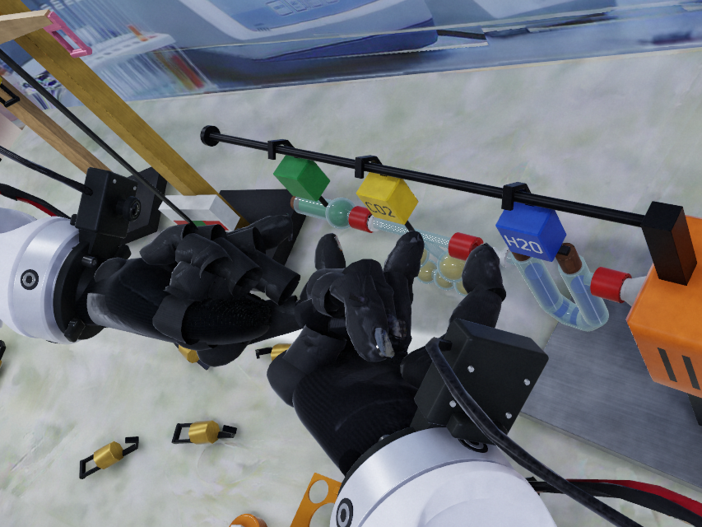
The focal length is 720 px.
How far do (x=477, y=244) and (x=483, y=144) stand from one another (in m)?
0.270

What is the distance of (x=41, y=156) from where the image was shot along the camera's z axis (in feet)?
3.931

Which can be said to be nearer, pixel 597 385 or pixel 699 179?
pixel 597 385

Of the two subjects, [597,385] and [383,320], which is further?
[597,385]

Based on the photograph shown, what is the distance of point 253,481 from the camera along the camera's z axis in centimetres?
63.3

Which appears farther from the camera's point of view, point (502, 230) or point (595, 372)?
point (595, 372)

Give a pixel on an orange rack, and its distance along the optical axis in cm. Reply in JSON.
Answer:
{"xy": [306, 517], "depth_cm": 51.8}

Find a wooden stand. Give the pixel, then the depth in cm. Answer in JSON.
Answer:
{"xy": [210, 203], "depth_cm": 71.0}

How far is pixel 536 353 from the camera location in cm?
27.8

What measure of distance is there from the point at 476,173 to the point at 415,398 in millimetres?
446

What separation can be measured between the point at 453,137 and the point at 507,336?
1.606 feet

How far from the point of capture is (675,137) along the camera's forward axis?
608mm

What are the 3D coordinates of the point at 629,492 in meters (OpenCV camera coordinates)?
(0.101, 0.083, 0.258)

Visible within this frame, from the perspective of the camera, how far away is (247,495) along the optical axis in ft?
2.059

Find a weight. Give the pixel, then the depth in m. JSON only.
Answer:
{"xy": [206, 429], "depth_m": 0.665}

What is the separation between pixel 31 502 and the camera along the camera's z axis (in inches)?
29.84

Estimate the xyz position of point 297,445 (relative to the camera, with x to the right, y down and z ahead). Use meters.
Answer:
(-0.047, 0.159, 0.630)

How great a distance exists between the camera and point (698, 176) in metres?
0.578

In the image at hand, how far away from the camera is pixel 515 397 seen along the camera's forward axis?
0.284m

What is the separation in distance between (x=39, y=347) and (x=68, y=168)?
34.3 cm
